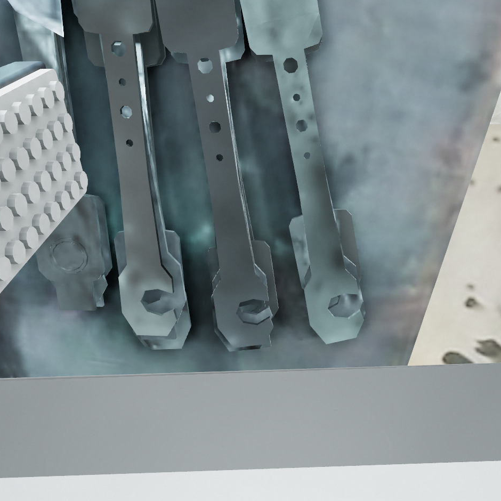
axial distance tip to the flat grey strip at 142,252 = 9 centimetres
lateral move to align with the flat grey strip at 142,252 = left 7 centimetres
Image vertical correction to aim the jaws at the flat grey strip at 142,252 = down
